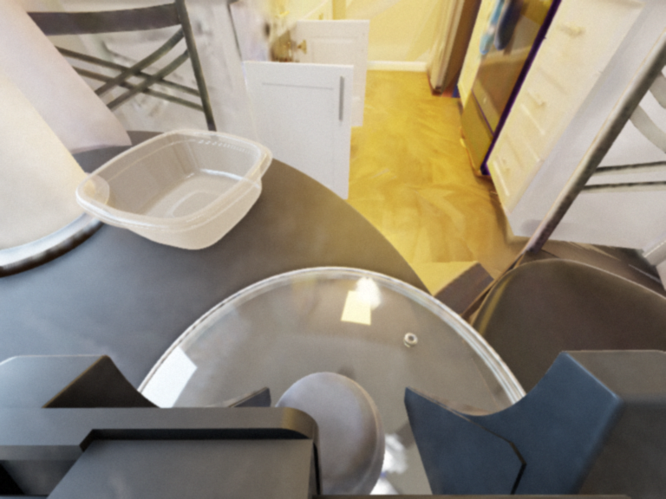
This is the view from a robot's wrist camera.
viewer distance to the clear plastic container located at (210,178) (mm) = 370
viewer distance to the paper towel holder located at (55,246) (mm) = 272
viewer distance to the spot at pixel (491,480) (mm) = 69
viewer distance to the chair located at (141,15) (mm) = 760
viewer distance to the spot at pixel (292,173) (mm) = 376
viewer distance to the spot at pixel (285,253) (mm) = 278
